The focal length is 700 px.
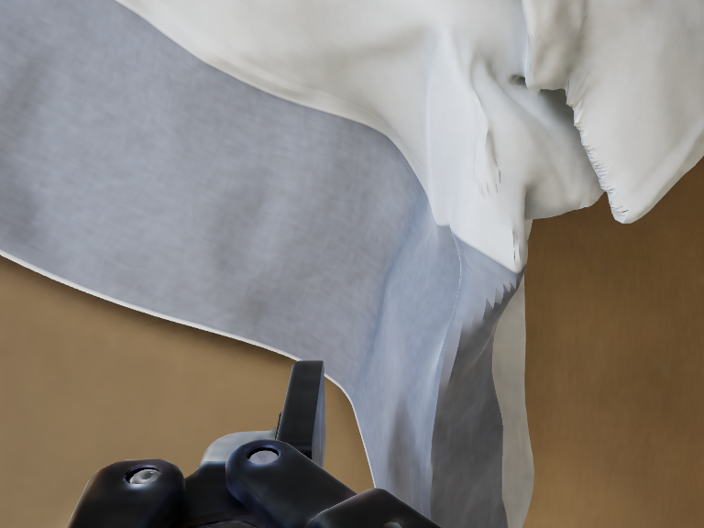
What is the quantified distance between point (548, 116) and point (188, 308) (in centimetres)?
11.7

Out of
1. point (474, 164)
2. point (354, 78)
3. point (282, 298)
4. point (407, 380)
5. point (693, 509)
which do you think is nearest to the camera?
point (474, 164)

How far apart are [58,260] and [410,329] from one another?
0.347ft

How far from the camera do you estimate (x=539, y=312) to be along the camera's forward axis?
0.267 m

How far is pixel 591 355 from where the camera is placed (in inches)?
10.66

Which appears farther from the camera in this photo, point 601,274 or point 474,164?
point 601,274

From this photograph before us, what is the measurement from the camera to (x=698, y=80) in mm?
161

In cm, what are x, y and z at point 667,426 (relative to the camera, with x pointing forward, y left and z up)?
(27.8, -12.5, -6.5)

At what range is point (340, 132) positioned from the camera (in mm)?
214

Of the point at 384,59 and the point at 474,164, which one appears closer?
the point at 474,164

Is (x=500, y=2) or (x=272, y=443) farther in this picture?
(x=500, y=2)

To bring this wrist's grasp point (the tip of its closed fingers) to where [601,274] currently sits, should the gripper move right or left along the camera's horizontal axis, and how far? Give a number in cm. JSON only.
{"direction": "right", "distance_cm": 6.2}

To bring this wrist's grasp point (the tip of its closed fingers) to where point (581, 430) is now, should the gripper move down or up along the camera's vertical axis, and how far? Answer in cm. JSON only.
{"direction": "down", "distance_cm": 3.6}

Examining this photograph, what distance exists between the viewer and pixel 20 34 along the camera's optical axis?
0.665ft

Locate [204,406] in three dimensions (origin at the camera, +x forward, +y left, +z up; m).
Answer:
(0.221, 0.047, -0.045)

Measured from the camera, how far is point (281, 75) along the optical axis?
203mm

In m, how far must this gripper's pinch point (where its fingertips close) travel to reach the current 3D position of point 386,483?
0.044

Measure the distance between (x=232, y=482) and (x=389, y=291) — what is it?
12.1 cm

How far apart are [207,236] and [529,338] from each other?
128 millimetres

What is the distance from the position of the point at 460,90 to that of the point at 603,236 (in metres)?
0.154

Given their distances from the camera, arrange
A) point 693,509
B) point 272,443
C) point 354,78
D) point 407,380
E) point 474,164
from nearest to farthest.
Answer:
point 272,443 < point 474,164 < point 407,380 < point 354,78 < point 693,509

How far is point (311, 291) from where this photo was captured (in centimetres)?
22.4

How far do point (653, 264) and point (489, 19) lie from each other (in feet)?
0.543

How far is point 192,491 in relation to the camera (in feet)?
0.362

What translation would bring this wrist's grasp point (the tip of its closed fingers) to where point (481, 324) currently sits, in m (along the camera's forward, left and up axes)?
(-0.035, 0.013, 0.016)

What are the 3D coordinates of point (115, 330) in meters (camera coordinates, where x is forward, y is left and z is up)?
(0.218, 0.073, -0.021)

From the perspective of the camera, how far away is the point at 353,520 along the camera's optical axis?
8.7 centimetres
